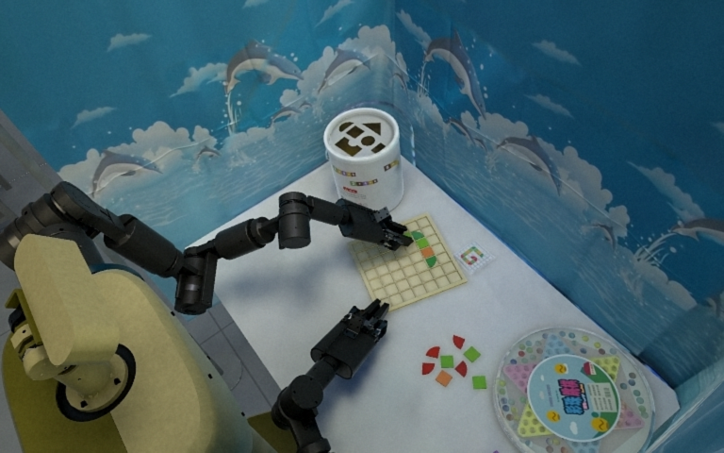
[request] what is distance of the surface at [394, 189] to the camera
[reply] Approximately 131.8cm.
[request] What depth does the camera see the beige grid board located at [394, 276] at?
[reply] Approximately 124.9cm.
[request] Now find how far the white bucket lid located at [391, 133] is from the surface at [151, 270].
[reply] Approximately 61.0cm.
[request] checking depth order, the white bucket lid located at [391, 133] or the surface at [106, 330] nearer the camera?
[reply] The surface at [106, 330].
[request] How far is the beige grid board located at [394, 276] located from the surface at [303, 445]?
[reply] Approximately 48.9cm.
